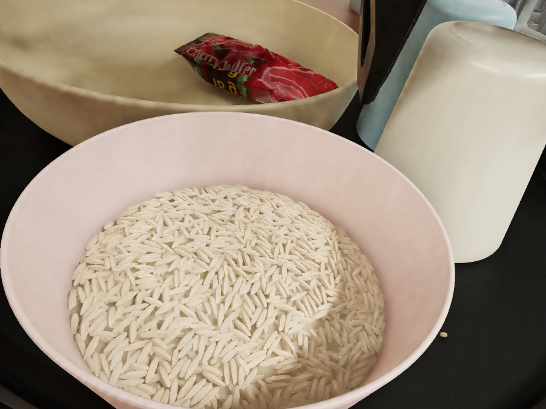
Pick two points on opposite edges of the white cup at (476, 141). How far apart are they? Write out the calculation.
Physical span ≈ 6.2 cm
Endpoints: (395, 105), (535, 168)
Span in pixels = √((535 − 395)² + (168 − 105)²) = 154 px
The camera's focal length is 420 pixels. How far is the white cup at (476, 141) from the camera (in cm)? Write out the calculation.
Depth = focal length × physical span ÷ span in pixels = 420 × 6.2 ÷ 154 = 16.9 cm
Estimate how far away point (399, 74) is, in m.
0.229
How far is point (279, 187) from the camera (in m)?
0.176
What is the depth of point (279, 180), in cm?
17.5
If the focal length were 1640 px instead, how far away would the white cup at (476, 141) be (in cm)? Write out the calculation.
Depth = focal length × physical span ÷ span in pixels = 1640 × 6.2 ÷ 154 = 66.0 cm
